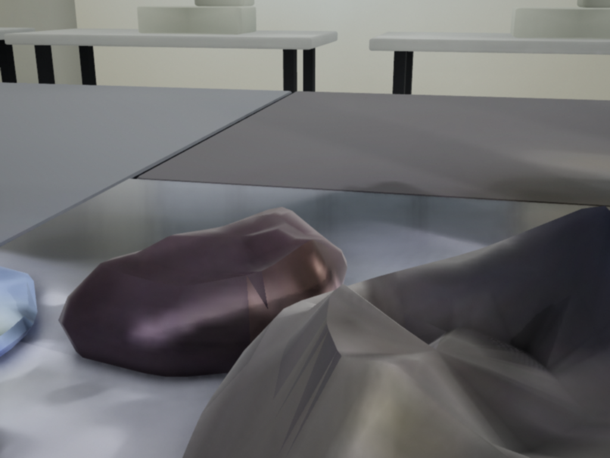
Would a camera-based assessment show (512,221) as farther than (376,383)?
Yes

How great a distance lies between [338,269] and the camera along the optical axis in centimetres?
29.8

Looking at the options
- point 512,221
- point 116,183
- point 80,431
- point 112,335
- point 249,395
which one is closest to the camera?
point 249,395

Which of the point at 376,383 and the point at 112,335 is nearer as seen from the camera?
the point at 376,383

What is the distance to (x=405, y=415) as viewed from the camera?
0.113 meters

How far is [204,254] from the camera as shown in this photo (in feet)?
0.862

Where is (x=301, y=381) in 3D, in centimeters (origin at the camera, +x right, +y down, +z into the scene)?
(-0.1, 3.1, 14.1)

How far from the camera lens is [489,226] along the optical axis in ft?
1.374

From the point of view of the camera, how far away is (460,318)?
20.3 cm

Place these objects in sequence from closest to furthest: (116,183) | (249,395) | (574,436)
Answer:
(574,436) < (249,395) < (116,183)

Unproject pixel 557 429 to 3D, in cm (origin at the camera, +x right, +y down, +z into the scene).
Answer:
(5.1, 4.0, 14.2)

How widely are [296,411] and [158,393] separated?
12.1 cm

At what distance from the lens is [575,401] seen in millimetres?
156

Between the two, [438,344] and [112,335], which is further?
[112,335]

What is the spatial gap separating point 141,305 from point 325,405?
140 millimetres

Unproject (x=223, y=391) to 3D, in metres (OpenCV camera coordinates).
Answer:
(-0.021, 0.042, 0.180)

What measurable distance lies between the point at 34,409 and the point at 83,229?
0.194 metres

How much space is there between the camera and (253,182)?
0.522 meters

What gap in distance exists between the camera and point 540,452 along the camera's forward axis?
0.133 m

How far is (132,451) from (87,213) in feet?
0.851

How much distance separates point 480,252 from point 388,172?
33.5 centimetres

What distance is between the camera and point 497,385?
152 mm

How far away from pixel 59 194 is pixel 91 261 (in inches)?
5.77
